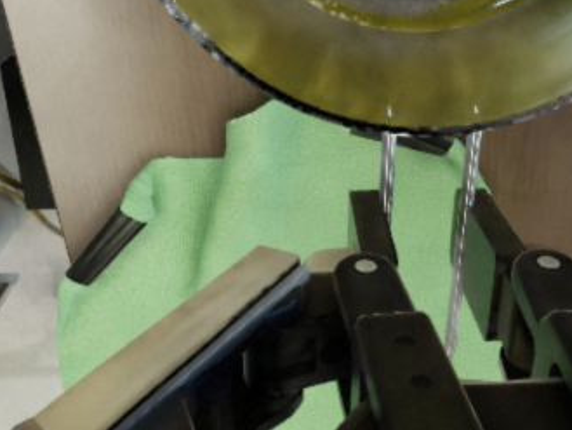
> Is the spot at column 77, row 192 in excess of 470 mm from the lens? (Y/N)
N.
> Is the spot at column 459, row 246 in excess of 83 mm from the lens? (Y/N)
Y.
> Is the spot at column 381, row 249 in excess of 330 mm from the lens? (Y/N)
N.
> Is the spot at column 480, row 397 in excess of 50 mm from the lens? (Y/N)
Y.
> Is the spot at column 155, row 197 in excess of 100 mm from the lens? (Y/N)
Y.
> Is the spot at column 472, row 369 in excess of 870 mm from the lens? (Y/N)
N.
